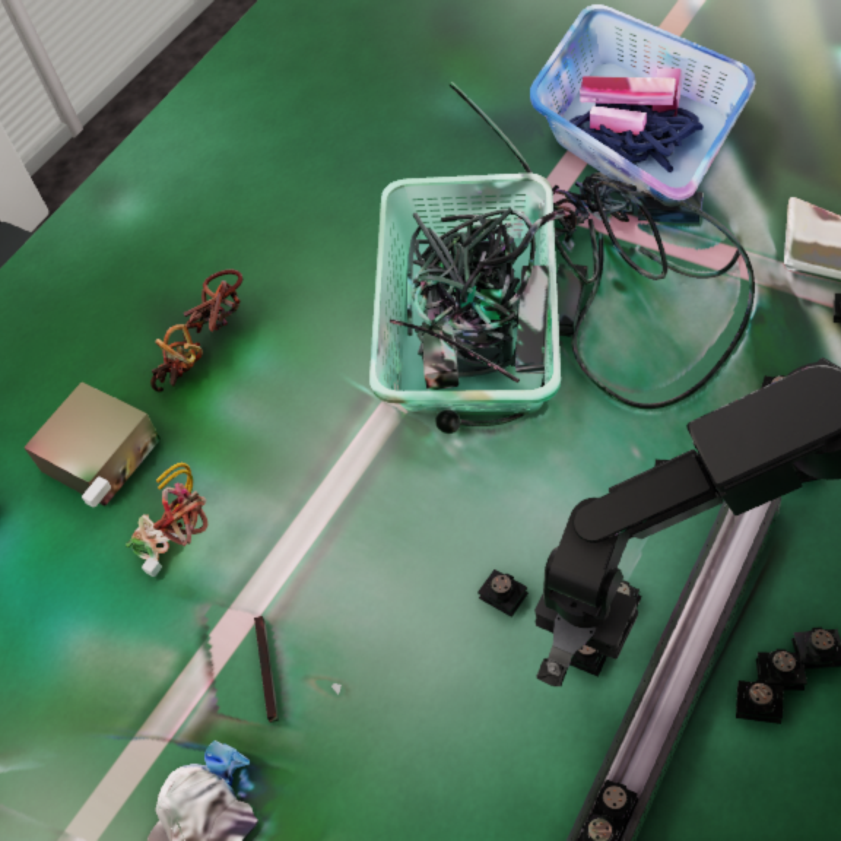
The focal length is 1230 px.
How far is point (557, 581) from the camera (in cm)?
134.3
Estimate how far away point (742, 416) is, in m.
1.260
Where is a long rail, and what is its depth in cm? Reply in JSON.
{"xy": [716, 583], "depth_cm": 156.2}
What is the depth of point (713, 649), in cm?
149.8
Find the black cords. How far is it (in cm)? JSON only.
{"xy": [463, 316], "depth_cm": 178.9}
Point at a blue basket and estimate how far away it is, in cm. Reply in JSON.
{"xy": [685, 168], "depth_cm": 201.3}
